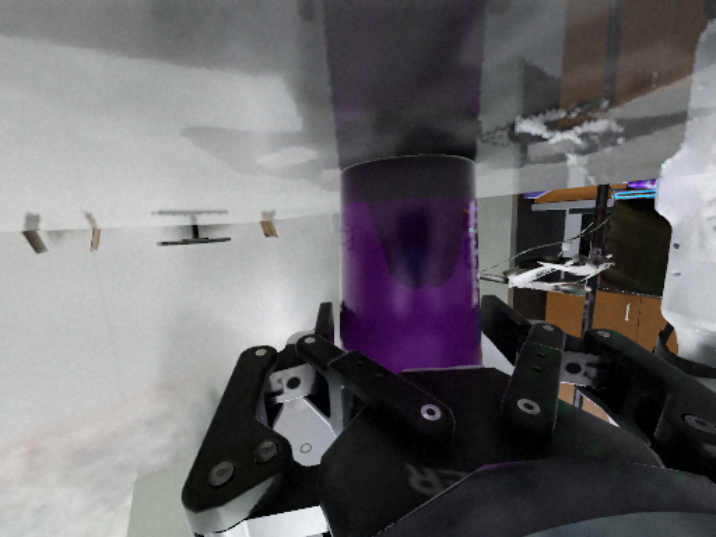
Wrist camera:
wrist-cam end effector alignment to the point at (713,175) (millimetres): right 360, up 78
the point at (713,175) distance along gripper axis (millimetres): 145
